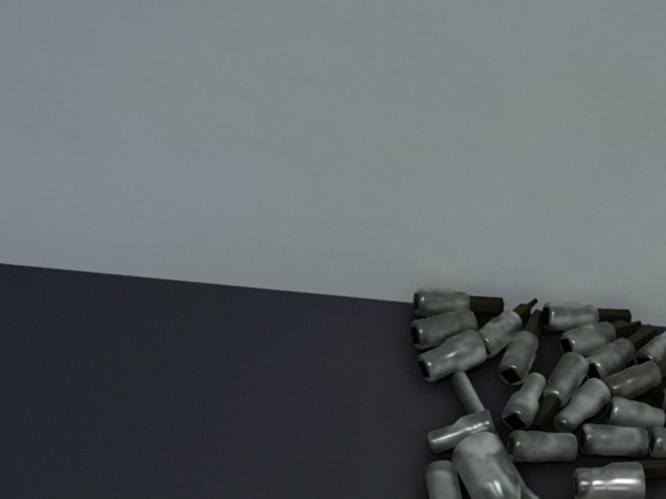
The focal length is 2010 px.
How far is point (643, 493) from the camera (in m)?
0.708
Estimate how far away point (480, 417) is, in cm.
71.6
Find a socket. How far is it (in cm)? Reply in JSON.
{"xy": [458, 356], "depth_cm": 73.9}
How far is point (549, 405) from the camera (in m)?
0.735
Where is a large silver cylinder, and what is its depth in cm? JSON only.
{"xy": [483, 486], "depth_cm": 69.7}
